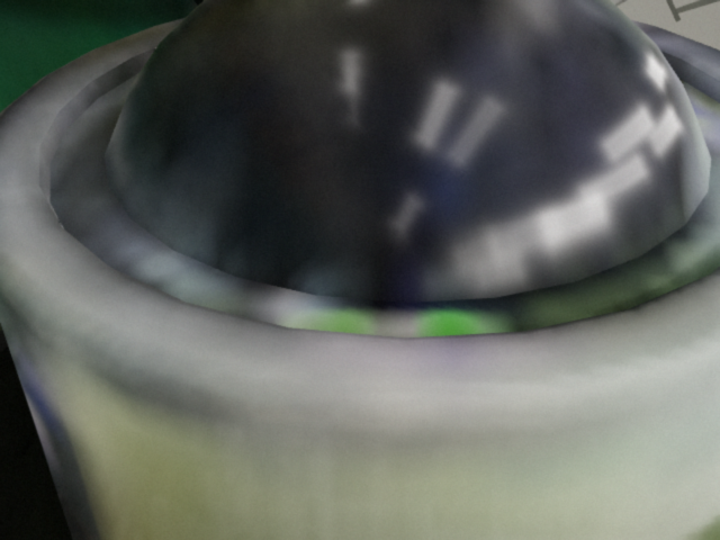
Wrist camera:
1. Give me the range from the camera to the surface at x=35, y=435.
6.2 centimeters
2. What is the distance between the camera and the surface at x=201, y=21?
4.6 centimeters
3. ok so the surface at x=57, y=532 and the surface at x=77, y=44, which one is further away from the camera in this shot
the surface at x=77, y=44
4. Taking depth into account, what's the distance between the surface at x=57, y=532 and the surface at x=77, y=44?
71.8 centimeters
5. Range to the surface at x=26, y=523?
6.0 centimeters
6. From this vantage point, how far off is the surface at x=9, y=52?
61.6 centimeters
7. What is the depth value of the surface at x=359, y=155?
3.8 centimeters
